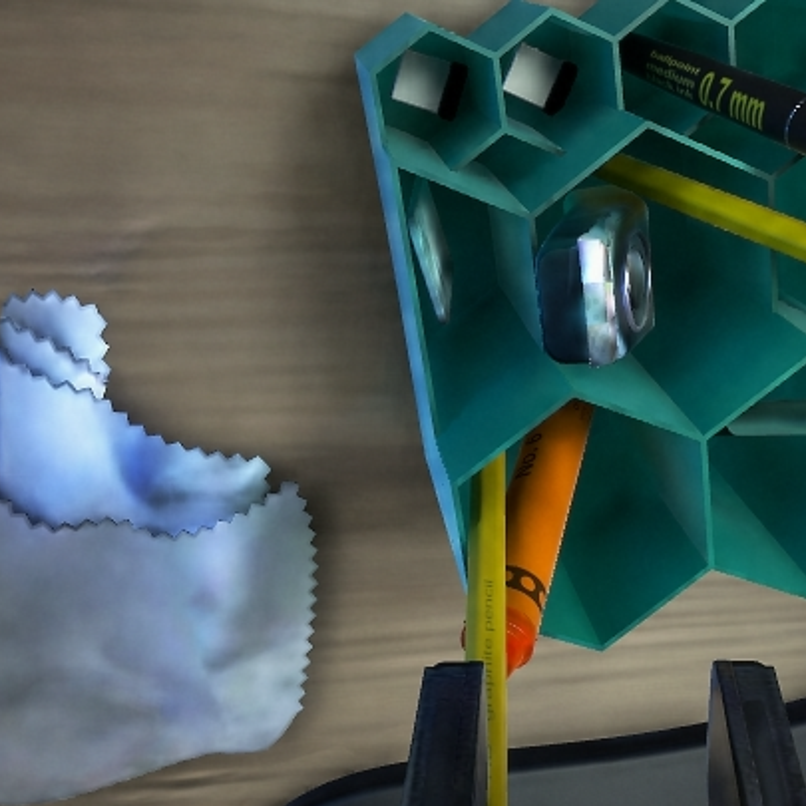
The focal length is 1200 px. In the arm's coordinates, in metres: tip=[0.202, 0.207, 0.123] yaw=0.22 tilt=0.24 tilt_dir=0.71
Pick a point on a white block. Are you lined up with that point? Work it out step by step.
White block: pixel (420, 88)
Going straight down, the gripper lands at: (433, 319)
Gap right in the picture ≈ -0.001 m
Gap up in the picture ≈ 0.057 m
Picture right, in the arm's axes = (cos(yaw), sin(yaw)) = (cos(0.22), sin(0.22)) = (0.976, 0.218)
Picture up, in the arm's axes = (-sin(yaw), cos(yaw)) = (-0.218, 0.976)
Move = gap right * picture right + gap up * picture up = -0.001 * (0.976, 0.218) + 0.057 * (-0.218, 0.976) = (-0.013, 0.055) m
Target = tip + move = (0.202, 0.207) + (-0.013, 0.055) = (0.189, 0.262) m
Length of the move = sqrt((-0.013)^2 + 0.055^2) = 0.057 m
Lined up (within 0.02 m)? 0.057 >= 0.02, so no
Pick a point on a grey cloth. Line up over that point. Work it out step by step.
Grey cloth: pixel (132, 665)
Going straight down, the gripper lands at: (433, 319)
Gap right in the picture ≈ -0.085 m
Gap up in the picture ≈ -0.088 m
Picture right, in the arm's axes = (cos(yaw), sin(yaw)) = (cos(0.22), sin(0.22)) = (0.976, 0.218)
Picture up, in the arm's axes = (-sin(yaw), cos(yaw)) = (-0.218, 0.976)
Move = gap right * picture right + gap up * picture up = -0.085 * (0.976, 0.218) + (-0.088) * (-0.218, 0.976) = (-0.064, -0.104) m
Target = tip + move = (0.202, 0.207) + (-0.064, -0.104) = (0.138, 0.103) m
Length of the move = sqrt((-0.064)^2 + (-0.104)^2) = 0.122 m
Lined up before the move (within 0.02 m)? 0.122 >= 0.02, so no
